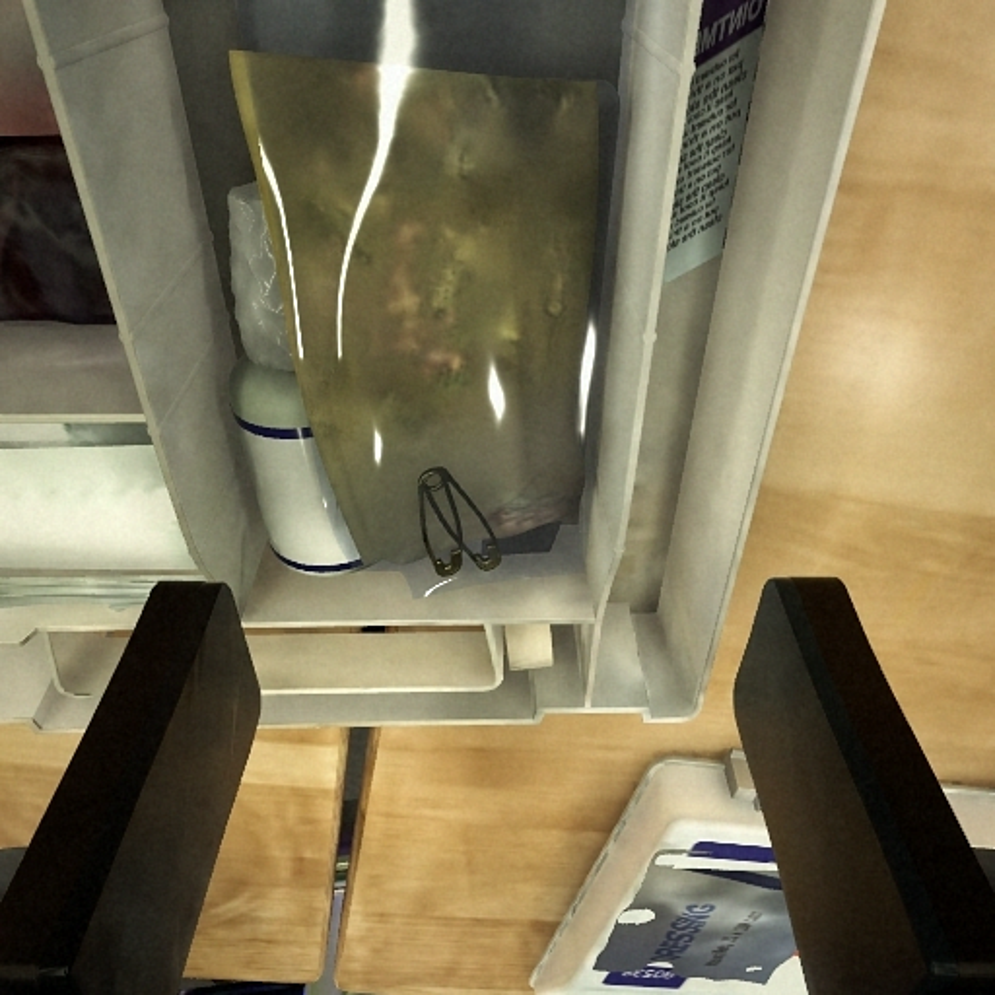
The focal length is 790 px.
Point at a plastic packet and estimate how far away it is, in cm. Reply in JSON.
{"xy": [416, 187], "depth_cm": 13.9}
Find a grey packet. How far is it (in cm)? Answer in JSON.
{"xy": [756, 931], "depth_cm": 32.2}
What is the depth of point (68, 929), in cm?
5.1
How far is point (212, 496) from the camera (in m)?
0.173
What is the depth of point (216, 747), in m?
0.075
